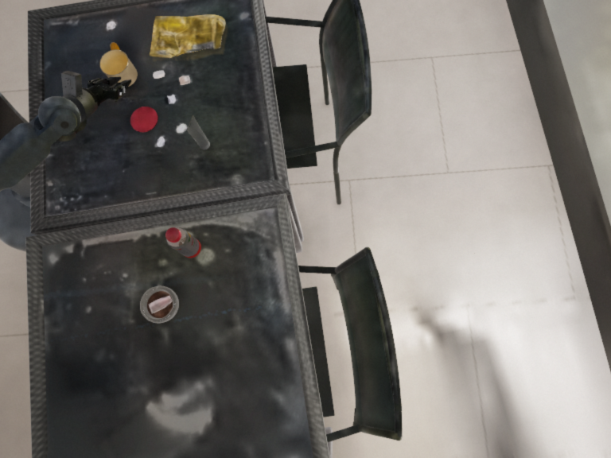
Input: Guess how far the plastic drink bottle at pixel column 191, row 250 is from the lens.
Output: 1.37 m.
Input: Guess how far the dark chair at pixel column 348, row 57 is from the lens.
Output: 1.56 m.
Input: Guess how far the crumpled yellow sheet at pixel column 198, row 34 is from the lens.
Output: 1.62 m.
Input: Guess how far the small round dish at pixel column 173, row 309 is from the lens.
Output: 1.37 m.
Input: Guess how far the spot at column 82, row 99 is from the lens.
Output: 1.25 m.
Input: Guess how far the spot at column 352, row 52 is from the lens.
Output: 1.54 m.
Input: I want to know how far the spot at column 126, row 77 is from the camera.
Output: 1.55 m.
